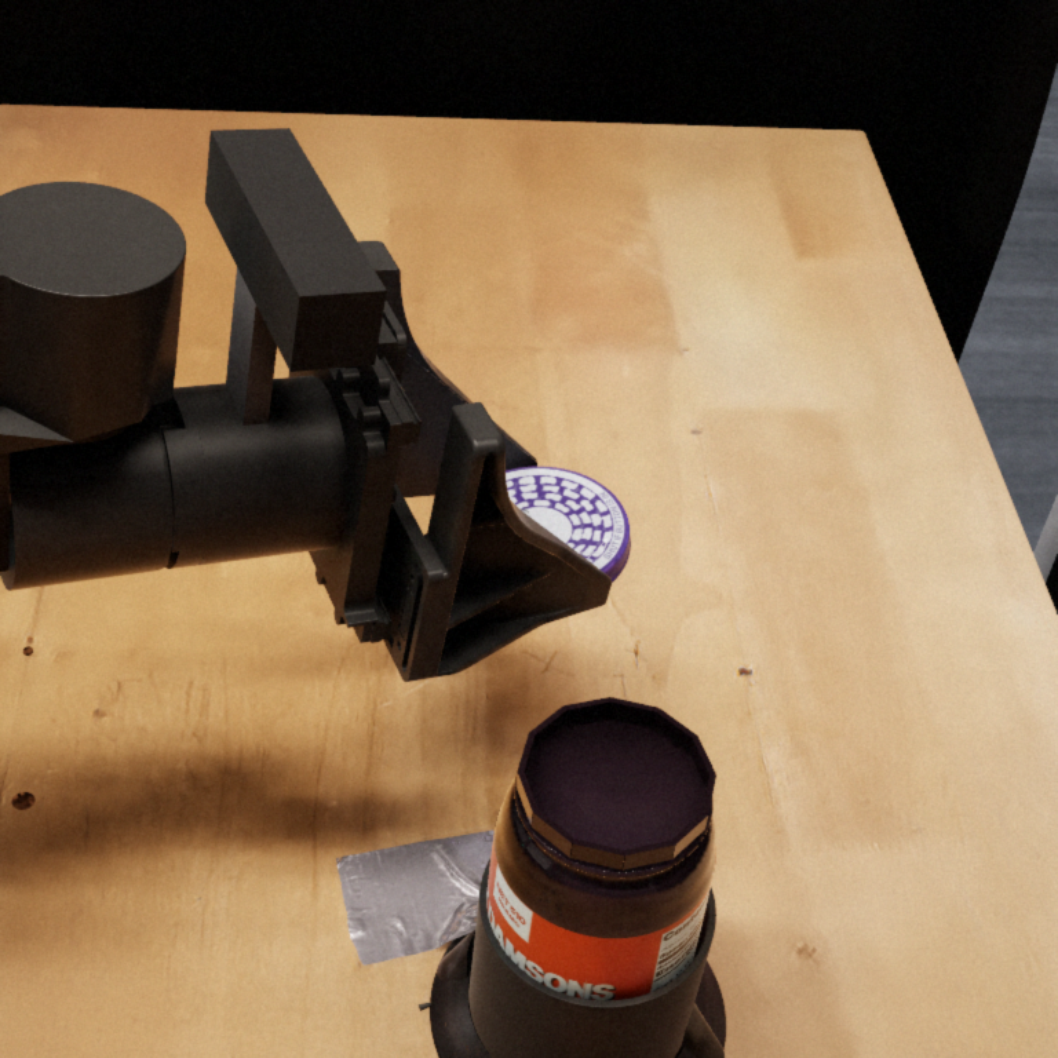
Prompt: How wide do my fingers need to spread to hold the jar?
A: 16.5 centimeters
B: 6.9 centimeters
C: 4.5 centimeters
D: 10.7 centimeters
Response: B

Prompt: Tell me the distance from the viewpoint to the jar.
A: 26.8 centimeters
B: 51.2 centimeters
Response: B

